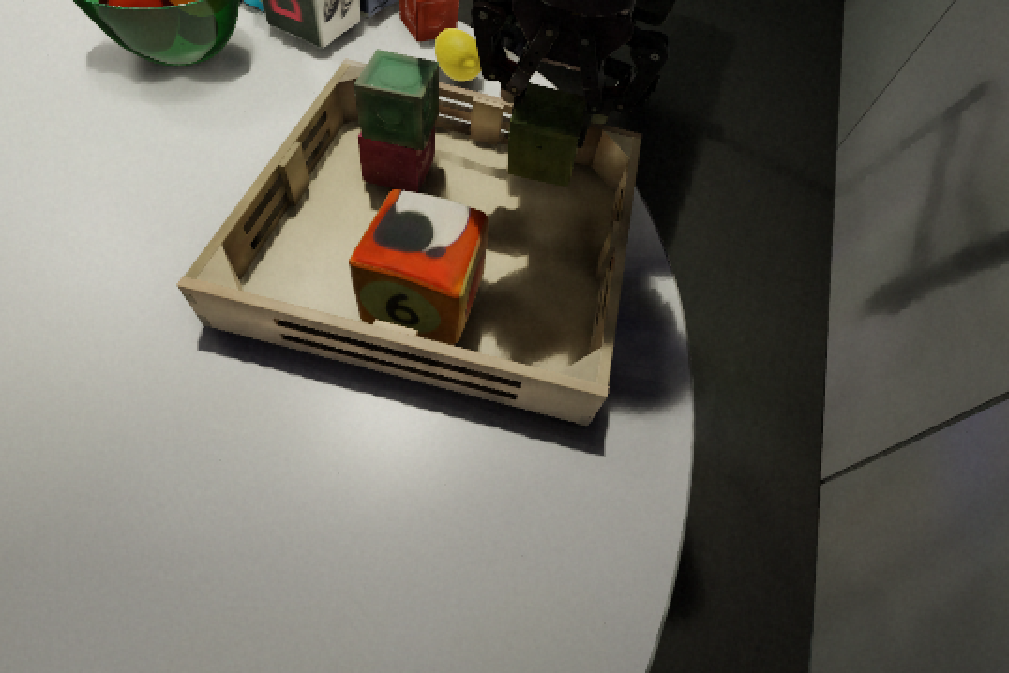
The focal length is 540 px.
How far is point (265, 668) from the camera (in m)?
0.294
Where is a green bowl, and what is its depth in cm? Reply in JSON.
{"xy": [152, 40], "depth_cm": 51.0}
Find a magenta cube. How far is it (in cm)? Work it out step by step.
Pixel: (402, 162)
Edge pixels: (360, 164), (433, 158)
Apparent size = √((433 − 360)² + (164 − 158)²) = 73 px
Real size ≈ 7.0 cm
Distance = focal length × real size / apparent size = 540 × 7.0 / 73 = 51.8 cm
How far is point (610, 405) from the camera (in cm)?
41.3
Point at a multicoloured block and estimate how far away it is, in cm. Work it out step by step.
Pixel: (391, 265)
Edge pixels: (356, 247), (481, 281)
Apparent size = √((481 − 356)² + (281 − 247)²) = 130 px
Real size ≈ 9.2 cm
Distance = focal length × real size / apparent size = 540 × 9.2 / 130 = 38.2 cm
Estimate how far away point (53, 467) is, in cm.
33.6
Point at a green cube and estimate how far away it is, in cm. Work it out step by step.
Pixel: (541, 149)
Edge pixels: (533, 179), (554, 88)
Apparent size = √((554 − 533)² + (179 − 88)²) = 93 px
Real size ≈ 7.6 cm
Distance = focal length × real size / apparent size = 540 × 7.6 / 93 = 44.1 cm
